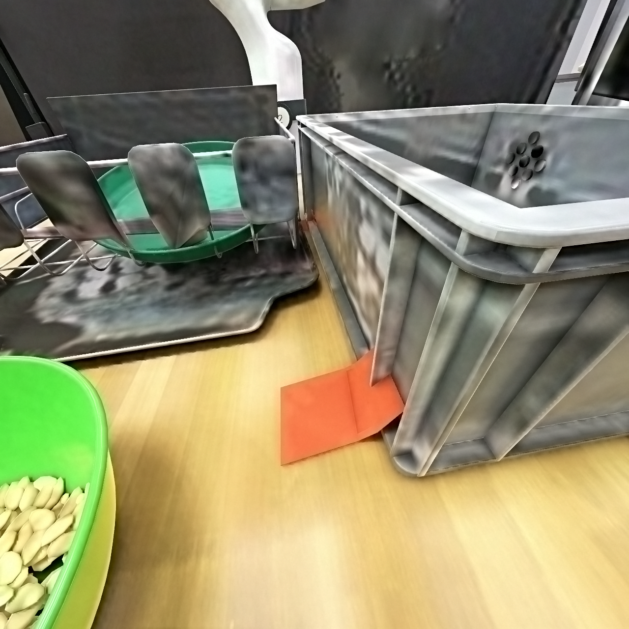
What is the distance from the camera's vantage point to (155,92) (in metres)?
0.367

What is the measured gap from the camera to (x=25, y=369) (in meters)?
0.113

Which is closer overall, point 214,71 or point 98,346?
point 98,346

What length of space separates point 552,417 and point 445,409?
90 millimetres

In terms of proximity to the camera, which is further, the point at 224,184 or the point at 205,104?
the point at 205,104

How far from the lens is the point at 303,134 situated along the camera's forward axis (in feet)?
1.055

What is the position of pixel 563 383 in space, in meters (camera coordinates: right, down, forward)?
(0.088, 0.024, 0.093)

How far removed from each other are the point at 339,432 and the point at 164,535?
0.094 meters

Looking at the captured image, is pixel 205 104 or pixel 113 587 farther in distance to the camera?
pixel 205 104

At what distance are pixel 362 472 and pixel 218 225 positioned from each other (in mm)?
203

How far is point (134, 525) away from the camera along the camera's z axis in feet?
0.406

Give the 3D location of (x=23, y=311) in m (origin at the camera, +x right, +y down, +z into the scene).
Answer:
(-0.263, -0.003, 0.239)

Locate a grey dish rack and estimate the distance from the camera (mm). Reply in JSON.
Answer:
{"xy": [184, 216], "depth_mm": 182}

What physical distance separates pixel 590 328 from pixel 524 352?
0.018 metres

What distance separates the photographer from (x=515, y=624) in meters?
0.095

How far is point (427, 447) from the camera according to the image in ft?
0.373

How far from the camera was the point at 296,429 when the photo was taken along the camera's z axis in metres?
0.153

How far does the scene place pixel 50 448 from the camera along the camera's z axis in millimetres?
127
